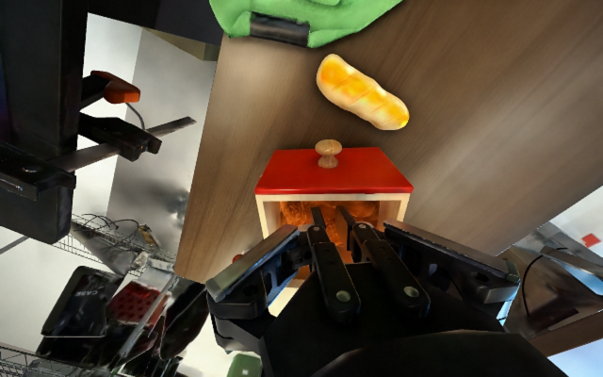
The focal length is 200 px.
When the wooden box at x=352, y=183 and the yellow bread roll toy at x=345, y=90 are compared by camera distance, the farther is the yellow bread roll toy.
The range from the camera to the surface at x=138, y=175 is 44 in.
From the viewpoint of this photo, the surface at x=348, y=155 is 8 in away.
